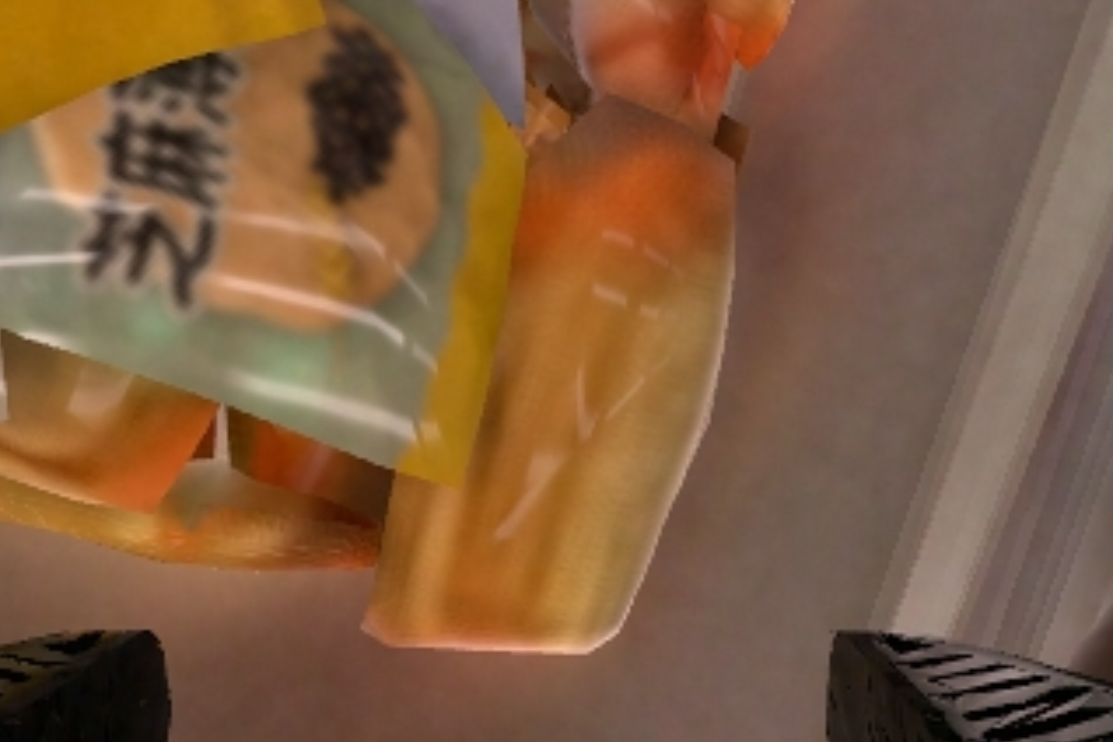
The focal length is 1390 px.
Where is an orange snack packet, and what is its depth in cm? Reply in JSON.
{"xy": [526, 540], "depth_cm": 23.6}
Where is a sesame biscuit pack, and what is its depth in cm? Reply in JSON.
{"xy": [260, 187], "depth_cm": 20.7}
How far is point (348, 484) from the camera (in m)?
0.266
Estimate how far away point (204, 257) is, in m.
0.203
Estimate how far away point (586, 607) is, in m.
0.241
